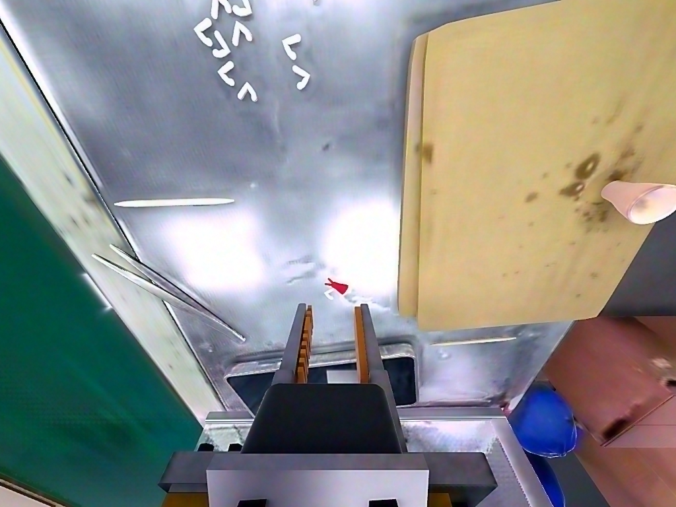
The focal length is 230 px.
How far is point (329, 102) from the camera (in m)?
0.104
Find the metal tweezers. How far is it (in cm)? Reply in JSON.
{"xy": [187, 302], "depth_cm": 16.6}
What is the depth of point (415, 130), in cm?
10.4
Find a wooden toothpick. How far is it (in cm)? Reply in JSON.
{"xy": [191, 202], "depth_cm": 12.6}
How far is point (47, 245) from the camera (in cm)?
15.1
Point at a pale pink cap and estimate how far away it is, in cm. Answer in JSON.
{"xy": [627, 196], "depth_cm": 9.6}
